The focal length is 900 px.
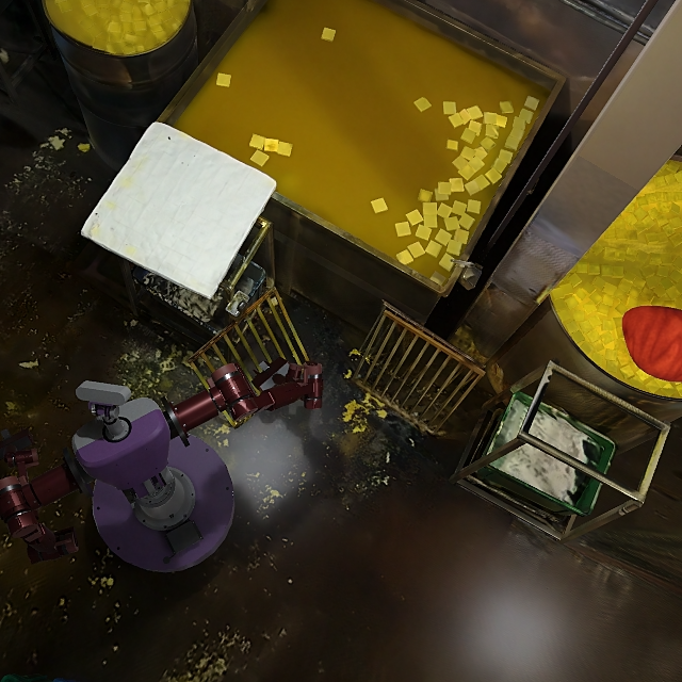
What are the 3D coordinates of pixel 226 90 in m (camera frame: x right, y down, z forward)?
(-0.455, -0.997, 3.559)

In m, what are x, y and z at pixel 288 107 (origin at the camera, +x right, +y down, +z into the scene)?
(-0.210, -0.930, 3.564)

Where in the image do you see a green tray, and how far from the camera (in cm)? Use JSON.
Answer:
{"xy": [548, 501], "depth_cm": 371.9}

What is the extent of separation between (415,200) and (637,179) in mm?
1246

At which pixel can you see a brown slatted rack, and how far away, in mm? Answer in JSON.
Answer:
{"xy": [451, 353], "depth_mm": 3578}

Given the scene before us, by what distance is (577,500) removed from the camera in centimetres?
378.6

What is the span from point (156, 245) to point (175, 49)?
834 mm

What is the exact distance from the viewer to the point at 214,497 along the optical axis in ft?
11.85

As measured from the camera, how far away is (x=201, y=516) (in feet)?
11.77

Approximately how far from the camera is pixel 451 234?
346.3cm

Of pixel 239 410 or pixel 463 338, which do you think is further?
pixel 463 338

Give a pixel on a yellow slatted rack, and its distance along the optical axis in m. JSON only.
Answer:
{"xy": [222, 359], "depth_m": 3.631}

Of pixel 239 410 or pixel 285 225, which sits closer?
pixel 239 410

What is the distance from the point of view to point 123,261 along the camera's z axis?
354.1 centimetres

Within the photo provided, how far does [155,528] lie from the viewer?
3546 mm

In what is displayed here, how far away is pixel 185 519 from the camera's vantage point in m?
3.57

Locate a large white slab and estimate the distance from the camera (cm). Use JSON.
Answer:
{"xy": [165, 193], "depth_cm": 323.1}

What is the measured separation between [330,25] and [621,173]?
175.2 cm

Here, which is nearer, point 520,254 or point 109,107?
point 520,254

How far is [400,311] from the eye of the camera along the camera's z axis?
3.58 metres

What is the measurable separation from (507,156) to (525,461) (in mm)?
1260
